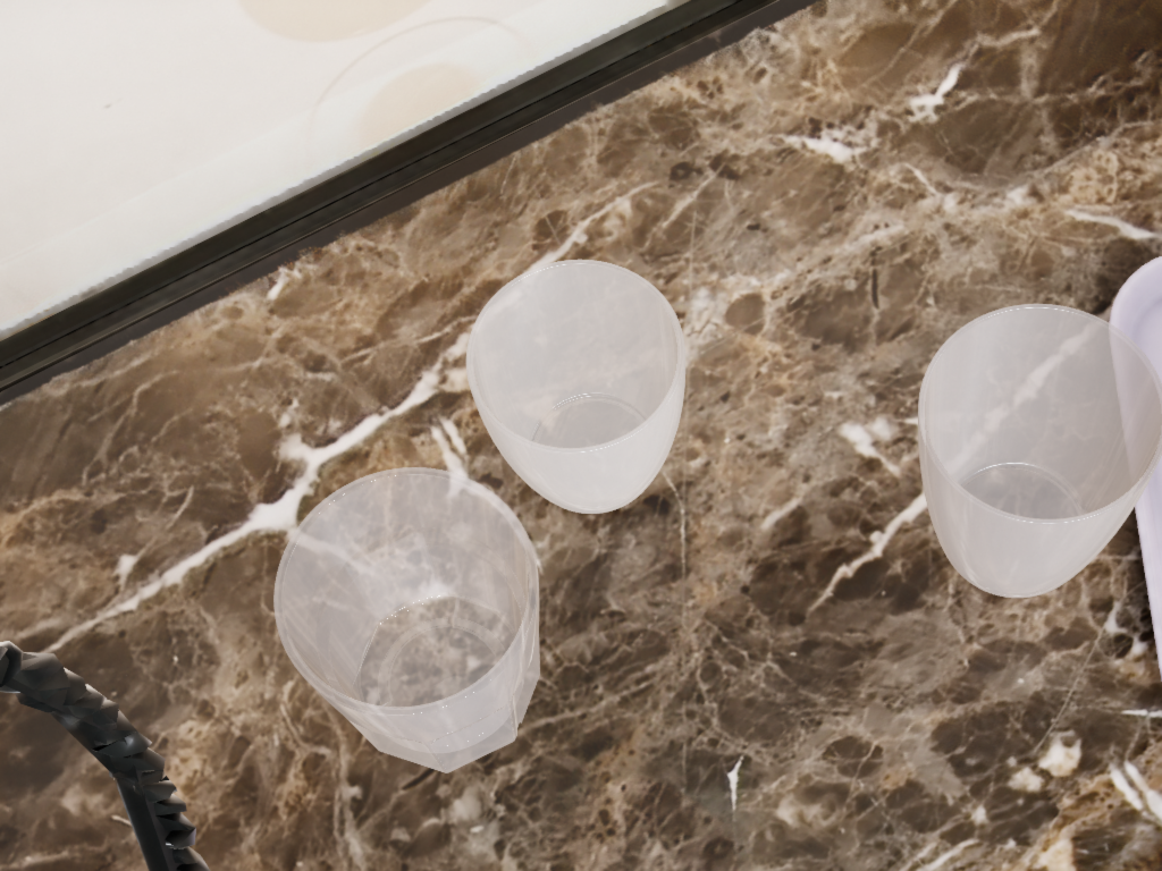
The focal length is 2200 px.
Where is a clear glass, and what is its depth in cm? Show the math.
Pixel: (390, 568)
Endpoints: (279, 566), (538, 652)
Size in pixels = √((538 - 279)² + (652 - 566)²) = 273 px
Real size ≈ 8.7 cm
Distance from the camera = focal length · real size / size in pixels = 2200 · 8.7 / 273 = 70.1 cm
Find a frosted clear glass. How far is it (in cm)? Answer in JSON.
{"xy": [1007, 456], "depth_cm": 78.3}
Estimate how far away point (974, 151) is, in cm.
84.7
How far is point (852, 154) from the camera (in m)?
0.85
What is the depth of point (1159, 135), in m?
0.84
